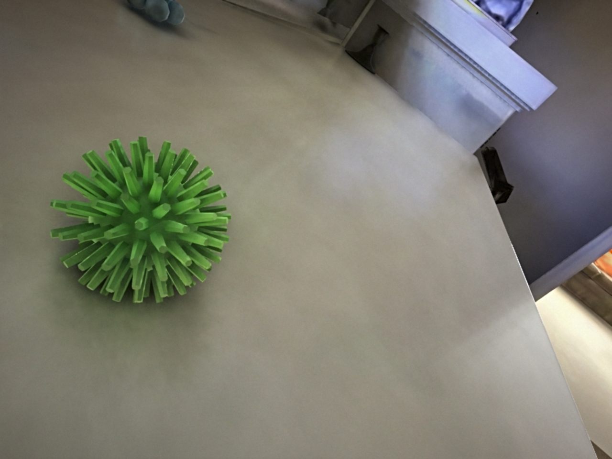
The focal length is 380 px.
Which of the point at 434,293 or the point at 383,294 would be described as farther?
the point at 434,293

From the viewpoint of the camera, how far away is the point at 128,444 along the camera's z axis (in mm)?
74

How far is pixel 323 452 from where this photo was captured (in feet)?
0.323

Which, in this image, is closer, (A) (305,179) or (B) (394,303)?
(B) (394,303)

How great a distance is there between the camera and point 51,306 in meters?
0.084

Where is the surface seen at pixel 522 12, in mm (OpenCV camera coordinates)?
(620, -621, 1076)

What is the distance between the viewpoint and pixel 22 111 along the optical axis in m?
0.122

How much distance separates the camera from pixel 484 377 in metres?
0.177

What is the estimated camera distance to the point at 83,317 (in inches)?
3.41

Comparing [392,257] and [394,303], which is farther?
[392,257]

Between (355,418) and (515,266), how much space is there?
0.322 metres

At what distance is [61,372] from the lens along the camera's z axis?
0.076 meters

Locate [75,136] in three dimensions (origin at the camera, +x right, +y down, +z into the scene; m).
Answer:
(-0.079, -0.032, 0.129)

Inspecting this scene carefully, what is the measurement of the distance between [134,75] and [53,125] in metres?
0.072

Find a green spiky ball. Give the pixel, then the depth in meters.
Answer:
(156, 206), 0.082 meters

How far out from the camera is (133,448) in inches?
2.92

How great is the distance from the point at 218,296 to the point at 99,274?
3.9 cm
